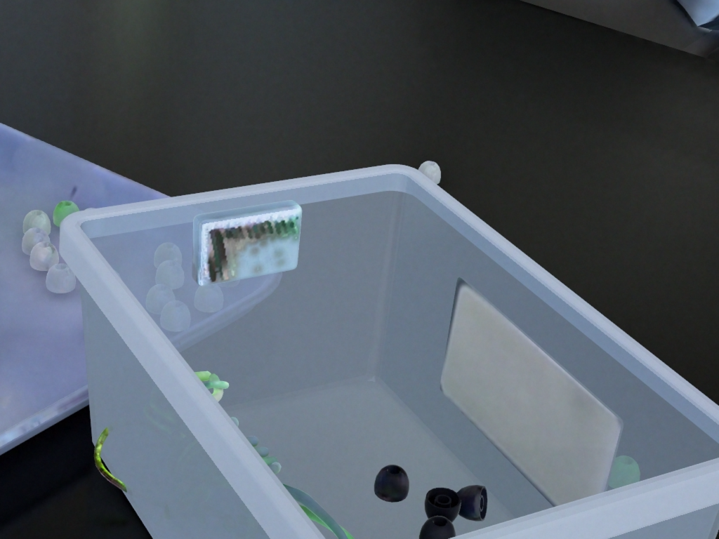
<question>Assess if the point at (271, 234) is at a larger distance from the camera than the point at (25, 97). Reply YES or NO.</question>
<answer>NO</answer>
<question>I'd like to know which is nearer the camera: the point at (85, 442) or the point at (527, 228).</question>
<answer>the point at (85, 442)</answer>
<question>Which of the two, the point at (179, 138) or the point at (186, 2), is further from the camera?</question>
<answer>the point at (186, 2)</answer>
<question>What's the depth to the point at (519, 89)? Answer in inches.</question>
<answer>about 29.3 in</answer>
